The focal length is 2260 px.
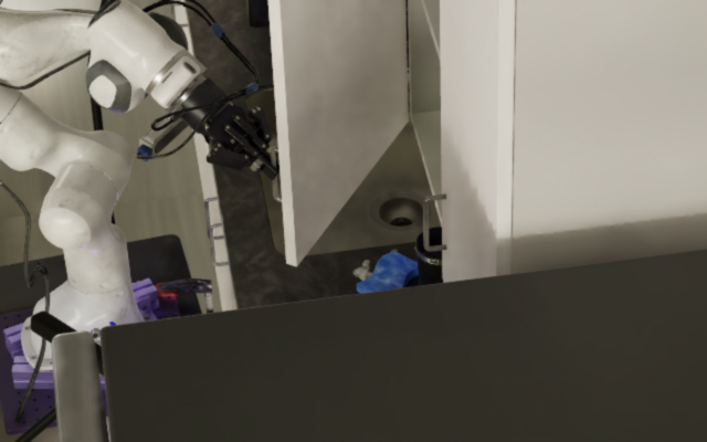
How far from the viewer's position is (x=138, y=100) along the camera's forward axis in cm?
343.4

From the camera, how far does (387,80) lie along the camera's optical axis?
3.56m

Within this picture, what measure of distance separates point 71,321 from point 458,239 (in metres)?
1.05

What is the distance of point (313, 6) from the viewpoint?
3.23m

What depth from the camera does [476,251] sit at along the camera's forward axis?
3.03m

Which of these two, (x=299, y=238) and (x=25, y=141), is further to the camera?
(x=25, y=141)

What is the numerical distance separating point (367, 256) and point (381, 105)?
62.6 centimetres

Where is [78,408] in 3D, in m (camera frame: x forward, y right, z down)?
(2.602, -0.316, 0.215)

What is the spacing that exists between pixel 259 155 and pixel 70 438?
91.0 centimetres

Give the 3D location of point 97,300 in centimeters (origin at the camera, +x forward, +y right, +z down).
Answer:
(397.0, -44.9, 13.9)

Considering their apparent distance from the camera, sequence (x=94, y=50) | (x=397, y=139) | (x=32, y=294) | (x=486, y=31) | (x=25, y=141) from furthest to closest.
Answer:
(x=397, y=139), (x=32, y=294), (x=25, y=141), (x=94, y=50), (x=486, y=31)

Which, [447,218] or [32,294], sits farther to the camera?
[32,294]

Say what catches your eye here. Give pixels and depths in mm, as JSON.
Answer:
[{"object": "cabinet door", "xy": [318, 90], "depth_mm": 3326}]

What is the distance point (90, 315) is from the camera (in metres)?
3.99

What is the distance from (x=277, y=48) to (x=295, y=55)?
1.95 inches

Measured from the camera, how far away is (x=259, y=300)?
406.7 centimetres

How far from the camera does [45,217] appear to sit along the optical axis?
378.3 centimetres

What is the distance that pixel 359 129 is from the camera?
138.41 inches
